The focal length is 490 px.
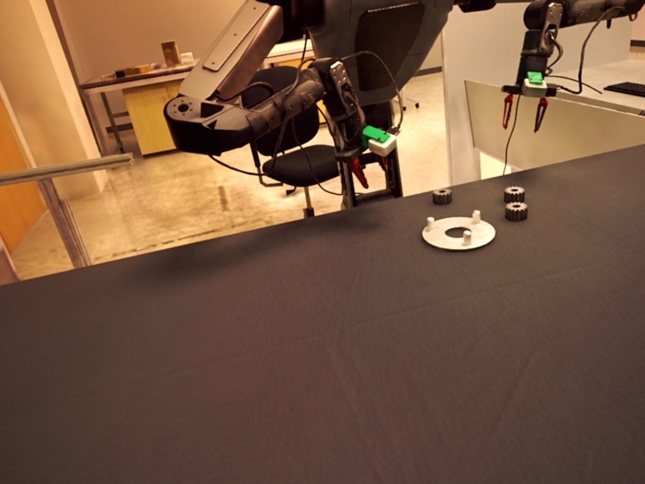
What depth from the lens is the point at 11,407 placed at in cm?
68.9

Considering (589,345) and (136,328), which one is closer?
(589,345)

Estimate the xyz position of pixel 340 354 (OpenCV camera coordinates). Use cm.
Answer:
(2.6, 16.0, 69.2)

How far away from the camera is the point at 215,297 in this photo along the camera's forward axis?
876 millimetres

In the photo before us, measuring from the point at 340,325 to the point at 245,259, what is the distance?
12.44 inches

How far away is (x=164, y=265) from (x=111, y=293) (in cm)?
12.1

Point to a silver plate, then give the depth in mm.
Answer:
(477, 234), 934 mm

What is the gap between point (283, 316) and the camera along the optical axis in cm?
79.6

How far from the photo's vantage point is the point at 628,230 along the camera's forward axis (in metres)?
0.886

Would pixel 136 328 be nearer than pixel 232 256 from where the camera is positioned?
Yes

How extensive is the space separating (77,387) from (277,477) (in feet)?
1.182

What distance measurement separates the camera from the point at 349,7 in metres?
0.988

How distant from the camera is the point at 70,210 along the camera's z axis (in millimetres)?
1492

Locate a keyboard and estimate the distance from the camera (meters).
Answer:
(640, 89), 2.182 meters

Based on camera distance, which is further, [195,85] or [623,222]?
[623,222]

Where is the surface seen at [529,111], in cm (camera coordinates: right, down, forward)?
(98.6, -62.3, 231.5)

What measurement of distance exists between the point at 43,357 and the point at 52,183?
790mm

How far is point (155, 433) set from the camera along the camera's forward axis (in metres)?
0.608

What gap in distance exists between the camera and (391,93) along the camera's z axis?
1288 millimetres
